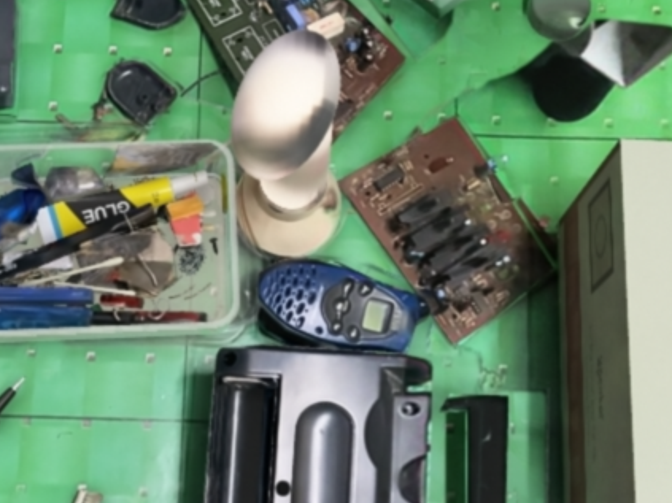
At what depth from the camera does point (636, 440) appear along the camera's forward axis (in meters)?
0.649

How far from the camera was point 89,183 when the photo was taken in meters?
0.795

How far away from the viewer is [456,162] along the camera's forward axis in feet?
2.756

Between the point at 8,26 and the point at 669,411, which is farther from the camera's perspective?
the point at 8,26

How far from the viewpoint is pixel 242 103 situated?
1.997 ft

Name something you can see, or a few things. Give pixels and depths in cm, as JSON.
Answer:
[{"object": "brown circuit board", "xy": [486, 245], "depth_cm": 81.5}, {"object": "cream cylindrical column", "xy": [278, 103], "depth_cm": 60.2}]

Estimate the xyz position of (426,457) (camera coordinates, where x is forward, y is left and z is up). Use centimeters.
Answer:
(73.2, -5.2, -12.0)

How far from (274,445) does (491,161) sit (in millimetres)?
248

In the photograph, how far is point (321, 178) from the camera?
711mm

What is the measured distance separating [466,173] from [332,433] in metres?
0.217

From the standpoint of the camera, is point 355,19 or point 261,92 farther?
point 355,19

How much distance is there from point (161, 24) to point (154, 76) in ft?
0.133

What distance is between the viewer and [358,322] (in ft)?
2.559

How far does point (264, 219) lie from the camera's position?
781mm

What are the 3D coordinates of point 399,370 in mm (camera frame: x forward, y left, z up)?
(736, -37, -70)

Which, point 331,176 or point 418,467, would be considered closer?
point 418,467

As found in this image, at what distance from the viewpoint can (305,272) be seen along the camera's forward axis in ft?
2.575

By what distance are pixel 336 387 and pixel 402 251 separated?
0.414 feet
